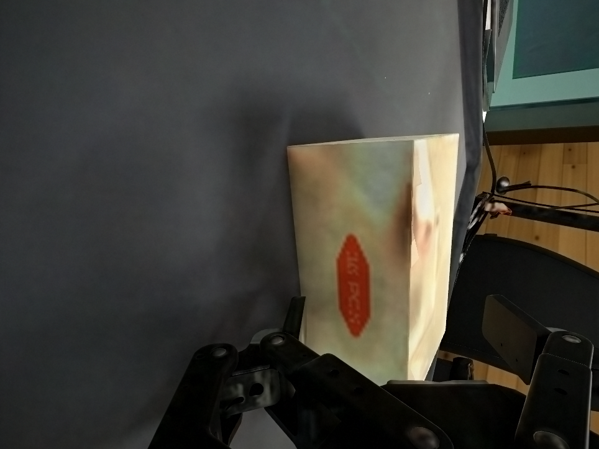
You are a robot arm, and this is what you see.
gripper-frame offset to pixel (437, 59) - right 87 millimetres; up 178 millimetres; forward 229 millimetres
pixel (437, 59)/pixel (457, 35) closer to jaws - pixel (437, 59)
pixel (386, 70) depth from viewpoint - 233 millimetres
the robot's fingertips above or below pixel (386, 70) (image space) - below
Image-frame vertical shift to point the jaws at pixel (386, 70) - up
